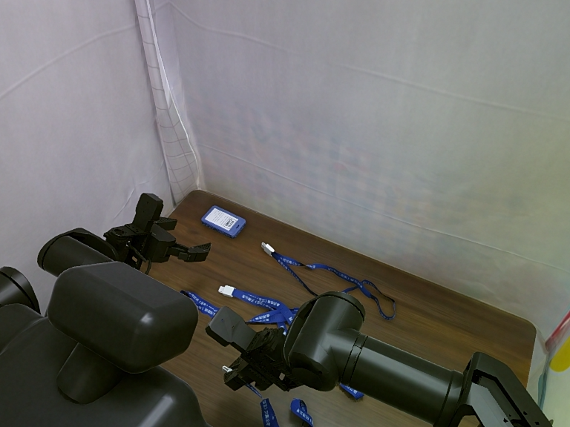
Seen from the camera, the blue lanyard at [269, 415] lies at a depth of 100.7 centimeters.
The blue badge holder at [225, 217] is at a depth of 143.4 centimeters.
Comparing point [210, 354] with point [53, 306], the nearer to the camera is point [53, 306].
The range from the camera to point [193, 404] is 60.4 centimeters.
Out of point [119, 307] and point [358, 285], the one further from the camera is point [358, 285].
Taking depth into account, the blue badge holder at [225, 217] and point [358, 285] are 41.5 centimeters apart.
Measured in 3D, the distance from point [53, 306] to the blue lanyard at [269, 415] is 57.8 centimeters.
